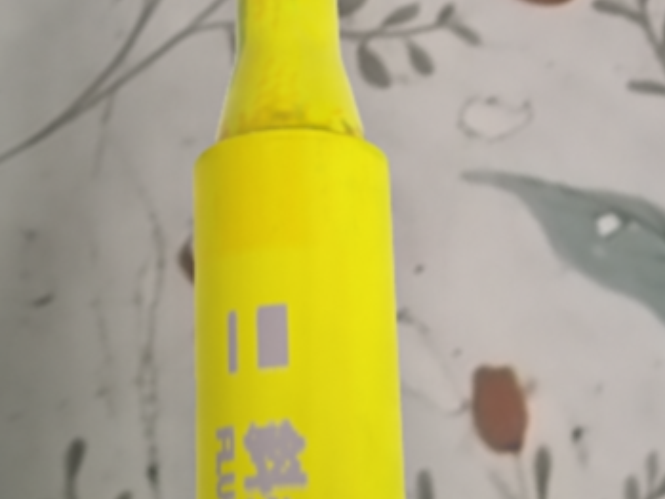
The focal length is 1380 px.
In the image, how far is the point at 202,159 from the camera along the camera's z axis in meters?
0.10

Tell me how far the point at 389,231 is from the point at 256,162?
0.038 ft

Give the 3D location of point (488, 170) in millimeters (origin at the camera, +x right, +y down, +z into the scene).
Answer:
(17, -9, 154)

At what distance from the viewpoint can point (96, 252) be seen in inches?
5.74

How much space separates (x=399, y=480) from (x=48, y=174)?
65 millimetres

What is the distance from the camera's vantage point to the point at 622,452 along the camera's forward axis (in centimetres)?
14.9

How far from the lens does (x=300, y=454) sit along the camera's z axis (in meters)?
0.09

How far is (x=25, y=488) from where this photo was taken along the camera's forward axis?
140 mm

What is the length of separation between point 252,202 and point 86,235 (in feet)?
0.17

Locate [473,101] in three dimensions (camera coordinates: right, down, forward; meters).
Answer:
(0.016, -0.016, 0.155)

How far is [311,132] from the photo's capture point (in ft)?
0.33

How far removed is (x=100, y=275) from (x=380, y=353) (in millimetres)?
55

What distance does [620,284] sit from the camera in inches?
6.02

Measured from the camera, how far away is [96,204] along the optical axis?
14.7cm

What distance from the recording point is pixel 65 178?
147 mm

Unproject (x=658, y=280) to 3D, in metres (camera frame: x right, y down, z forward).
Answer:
(0.036, 0.004, 0.153)
